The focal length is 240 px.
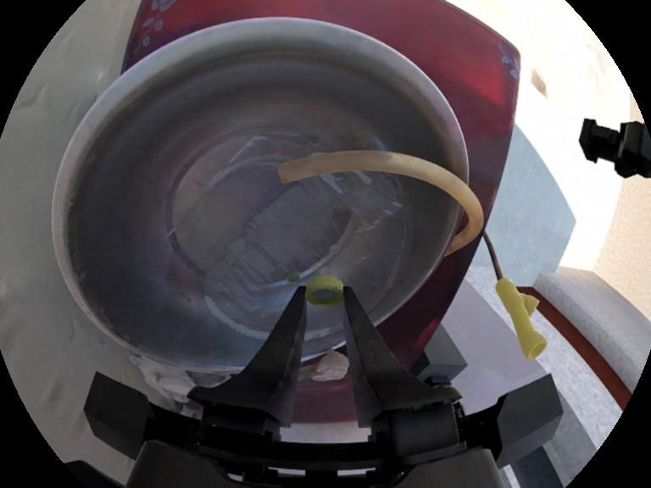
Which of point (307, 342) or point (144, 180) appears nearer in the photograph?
point (144, 180)

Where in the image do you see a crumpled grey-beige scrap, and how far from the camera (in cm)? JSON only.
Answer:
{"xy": [331, 366], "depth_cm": 30.1}

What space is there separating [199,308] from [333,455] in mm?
267

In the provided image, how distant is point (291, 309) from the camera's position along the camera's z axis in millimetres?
106

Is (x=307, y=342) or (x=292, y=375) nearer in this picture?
(x=292, y=375)

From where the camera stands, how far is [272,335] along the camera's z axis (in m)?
0.09

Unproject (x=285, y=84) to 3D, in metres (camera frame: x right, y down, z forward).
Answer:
(-0.028, -0.111, 0.136)

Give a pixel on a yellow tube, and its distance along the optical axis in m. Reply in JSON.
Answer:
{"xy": [531, 349], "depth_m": 0.096}

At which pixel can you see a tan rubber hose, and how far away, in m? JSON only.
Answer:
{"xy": [374, 163], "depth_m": 0.151}

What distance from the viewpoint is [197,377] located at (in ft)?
0.86

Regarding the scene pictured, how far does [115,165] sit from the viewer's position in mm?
100

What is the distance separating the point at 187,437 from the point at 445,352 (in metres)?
0.53

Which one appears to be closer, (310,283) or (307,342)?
(310,283)

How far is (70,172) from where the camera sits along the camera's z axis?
0.06 m

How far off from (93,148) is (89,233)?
0.07m

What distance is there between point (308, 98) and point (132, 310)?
254mm

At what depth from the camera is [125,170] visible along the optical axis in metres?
0.12

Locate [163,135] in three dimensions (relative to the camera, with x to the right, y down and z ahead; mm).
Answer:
(-119, -79, 131)

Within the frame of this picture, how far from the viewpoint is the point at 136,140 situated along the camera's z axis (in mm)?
102

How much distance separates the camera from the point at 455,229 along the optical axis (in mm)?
219

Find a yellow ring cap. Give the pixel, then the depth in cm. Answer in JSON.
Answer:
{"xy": [315, 285], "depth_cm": 11.7}
